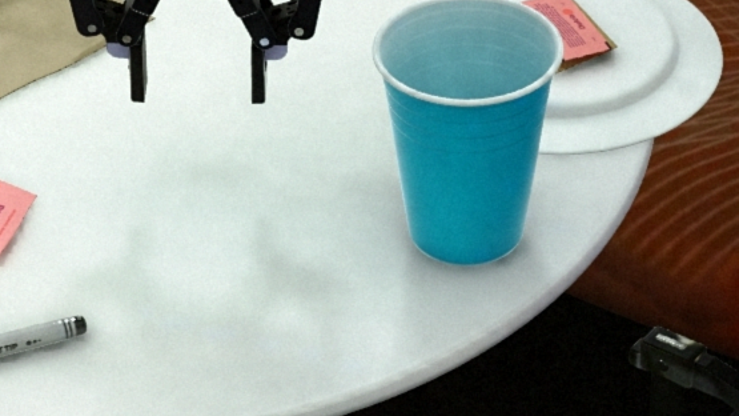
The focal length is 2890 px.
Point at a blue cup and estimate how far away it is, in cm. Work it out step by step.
Pixel: (457, 194)
Edge pixels: (389, 111), (539, 145)
Size in the image = √((539 - 389)² + (145 - 111)²) = 154 px
Real size ≈ 7.9 cm
Distance from the camera = focal length · real size / size in the image = 2890 · 7.9 / 154 = 148.3 cm
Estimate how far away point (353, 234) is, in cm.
153.9
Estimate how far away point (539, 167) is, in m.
1.575
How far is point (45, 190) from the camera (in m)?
1.581
